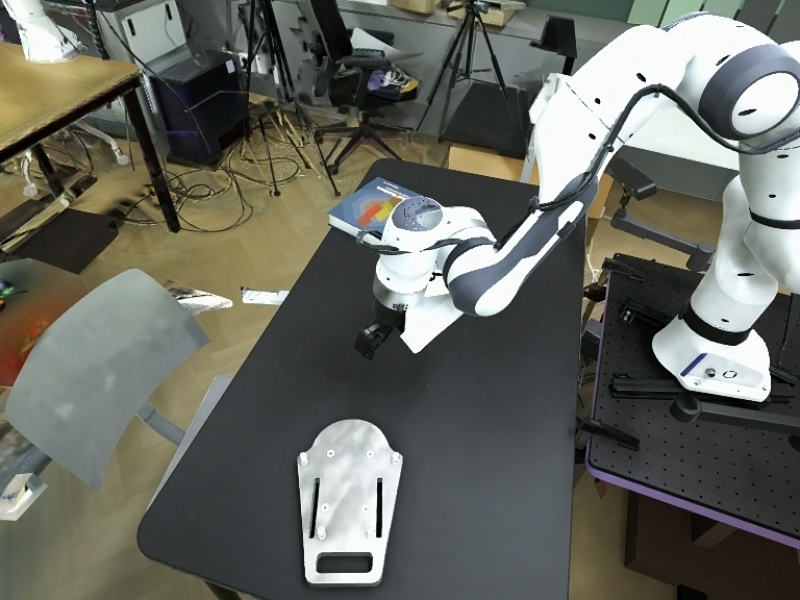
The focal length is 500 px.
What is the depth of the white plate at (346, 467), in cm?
83.5
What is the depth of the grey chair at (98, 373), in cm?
105.6
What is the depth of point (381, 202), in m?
1.413
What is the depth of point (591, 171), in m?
0.605
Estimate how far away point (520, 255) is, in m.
0.667
